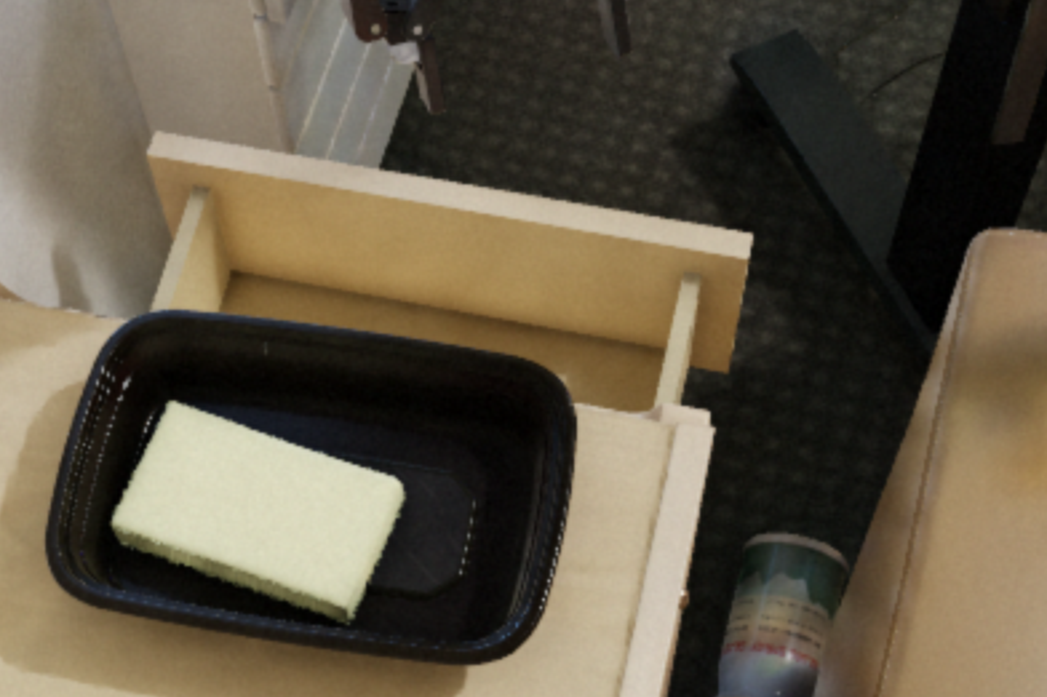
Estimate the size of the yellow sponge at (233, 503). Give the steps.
True size ≈ 11.8 cm
Opposite edges: (136, 470), (381, 554)
Apparent size = √((381 − 136)² + (554 − 470)²) = 259 px
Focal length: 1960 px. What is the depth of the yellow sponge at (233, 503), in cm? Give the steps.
Distance from the camera = focal length × true size / apparent size = 1960 × 11.8 / 259 = 89.3 cm
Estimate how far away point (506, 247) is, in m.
1.244
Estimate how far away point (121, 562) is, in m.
0.891
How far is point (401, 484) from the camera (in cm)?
89.6
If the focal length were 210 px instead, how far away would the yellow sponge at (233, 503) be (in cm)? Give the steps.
Distance from the camera = focal length × true size / apparent size = 210 × 11.8 / 259 = 9.6 cm
